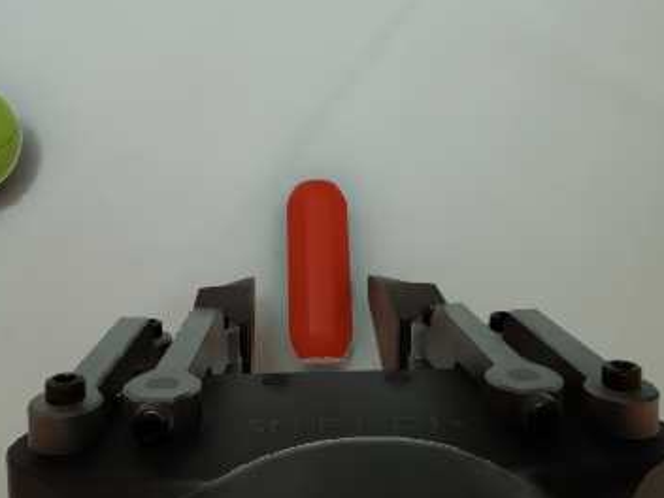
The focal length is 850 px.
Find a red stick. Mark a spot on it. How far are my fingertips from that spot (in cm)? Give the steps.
Where the fingertips would meet: pixel (311, 287), depth ≈ 23.4 cm
Red stick: pixel (315, 302), depth ≈ 22.9 cm
Forward = object depth − fingertip depth = 22.9 − 23.4 = -0.5 cm
Right of the fingertips ≈ 0.1 cm
Down from the fingertips ≈ 0.3 cm
Straight-line distance = √(forward² + right² + down²) = √((-0.5)² + 0.1² + 0.3²) = 0.6 cm
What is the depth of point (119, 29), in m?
0.281
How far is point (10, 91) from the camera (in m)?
0.271
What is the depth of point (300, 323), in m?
0.228
